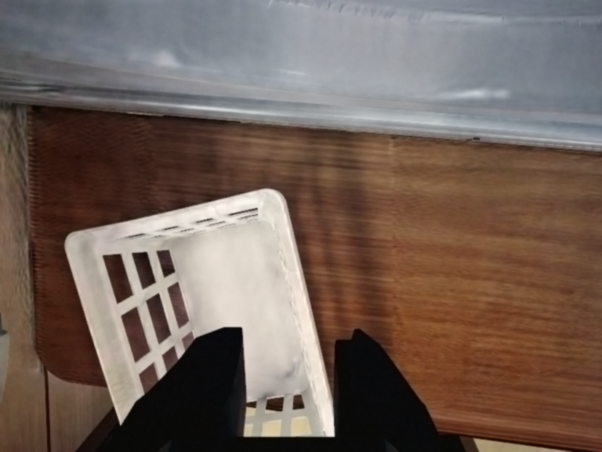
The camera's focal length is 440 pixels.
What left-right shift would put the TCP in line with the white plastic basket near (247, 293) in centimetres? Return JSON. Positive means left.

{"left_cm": 2.7}

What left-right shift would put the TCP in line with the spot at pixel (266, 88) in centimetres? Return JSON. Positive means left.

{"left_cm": 0.8}

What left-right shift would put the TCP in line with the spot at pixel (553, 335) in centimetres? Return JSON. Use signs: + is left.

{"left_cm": -14.4}

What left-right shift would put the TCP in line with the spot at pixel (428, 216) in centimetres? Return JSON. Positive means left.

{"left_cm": -7.3}

